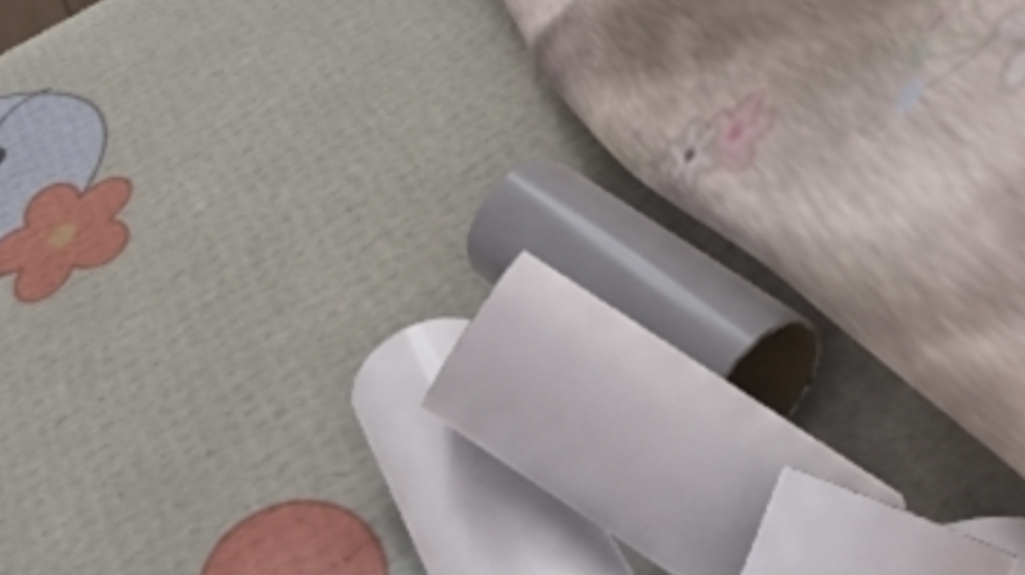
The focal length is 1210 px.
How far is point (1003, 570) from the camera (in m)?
0.21
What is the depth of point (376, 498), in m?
0.34
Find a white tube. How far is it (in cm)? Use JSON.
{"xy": [614, 460], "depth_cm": 25.5}
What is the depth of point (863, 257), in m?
0.26
